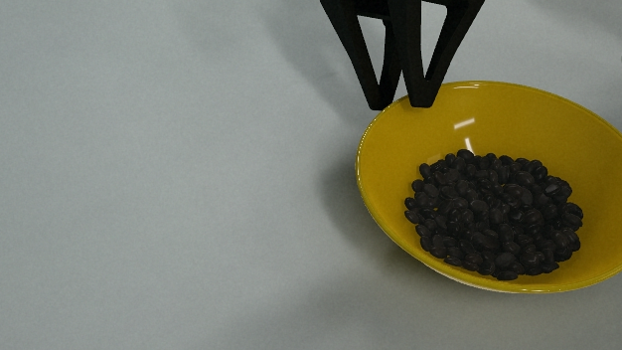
Q: Estimate the true distance between pixel x=212, y=15 and pixel x=401, y=202. Measure in centimeters.
A: 27.2
Q: What depth does the camera see pixel x=116, y=104 at in centimeters?
A: 42.7
Q: What distance is pixel x=401, y=202 from the camera at in centimeters?
A: 33.5
Q: Estimate depth: pixel x=117, y=98. Measure in centimeters.
A: 43.2
Q: What's the depth of pixel x=110, y=218 in this frame in centimeters?
A: 35.0
